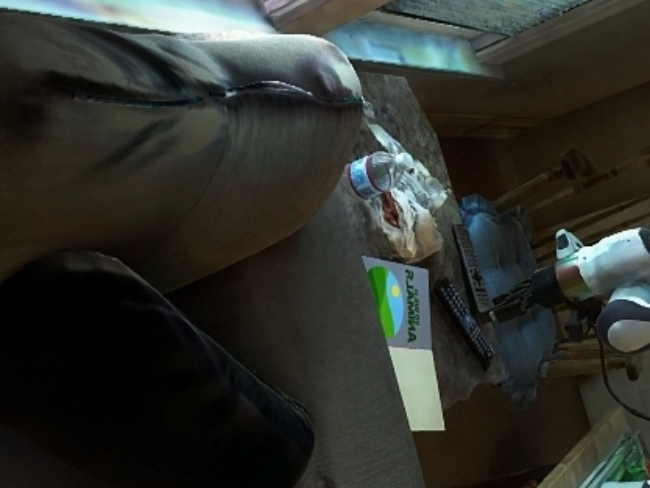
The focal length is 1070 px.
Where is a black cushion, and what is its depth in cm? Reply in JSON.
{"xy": [109, 413], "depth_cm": 119.8}
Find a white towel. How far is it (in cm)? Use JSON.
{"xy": [384, 211], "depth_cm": 190.1}
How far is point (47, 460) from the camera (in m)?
1.37
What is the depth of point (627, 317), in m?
1.77
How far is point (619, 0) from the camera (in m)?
2.35
